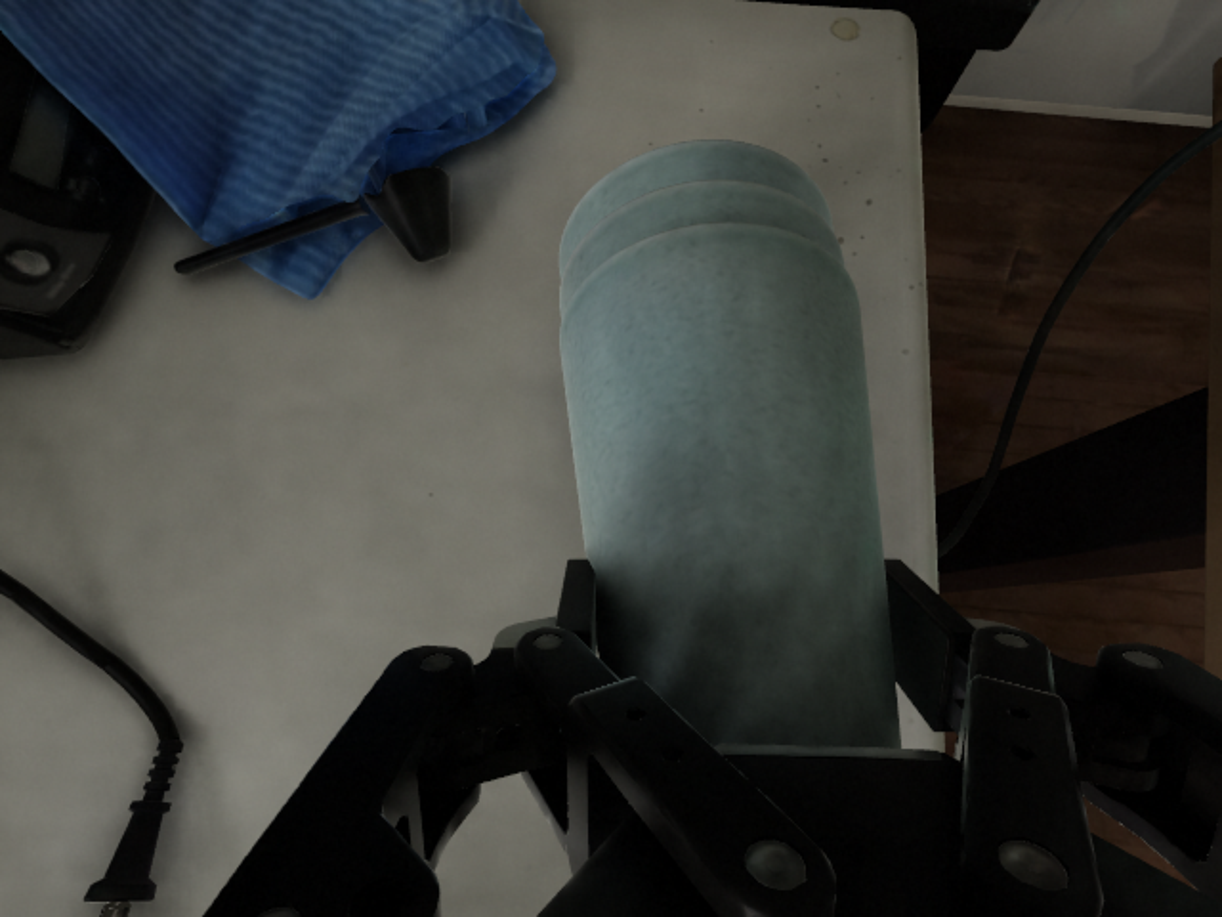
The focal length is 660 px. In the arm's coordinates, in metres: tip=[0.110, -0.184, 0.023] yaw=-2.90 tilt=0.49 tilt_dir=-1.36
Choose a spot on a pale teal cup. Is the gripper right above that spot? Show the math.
Pale teal cup: at (621, 190)
Where the gripper would land: (711, 588)
Offset right in the image: about -0.026 m
Offset up in the image: about 0.107 m
Image right, in the arm's axes = (cos(yaw), sin(yaw)) = (cos(-2.90), sin(-2.90)) = (-0.971, -0.239)
Image up, in the arm's axes = (-sin(yaw), cos(yaw)) = (0.239, -0.971)
Move = offset right * image right + offset up * image up = -0.026 * (-0.971, -0.239) + 0.107 * (0.239, -0.971) = (0.051, -0.098) m
New position = tip + move = (0.110, -0.184) + (0.051, -0.098) = (0.161, -0.282) m
Distance to move = sqrt(0.051^2 + (-0.098)^2) = 0.110 m
Lined up (within 0.02 m)? 0.110 >= 0.02, so no
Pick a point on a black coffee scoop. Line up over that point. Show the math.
Black coffee scoop: at (405, 197)
Where the gripper would land: (711, 588)
Offset right in the image: about -0.102 m
Offset up in the image: about 0.142 m
Image right, in the arm's axes = (cos(yaw), sin(yaw)) = (cos(-2.90), sin(-2.90)) = (-0.971, -0.239)
Image up, in the arm's axes = (-sin(yaw), cos(yaw)) = (0.239, -0.971)
Move = offset right * image right + offset up * image up = -0.102 * (-0.971, -0.239) + 0.142 * (0.239, -0.971) = (0.133, -0.114) m
New position = tip + move = (0.110, -0.184) + (0.133, -0.114) = (0.243, -0.298) m
Distance to move = sqrt(0.133^2 + (-0.114)^2) = 0.175 m
Lined up already (within 0.02 m)? 0.175 >= 0.02, so no
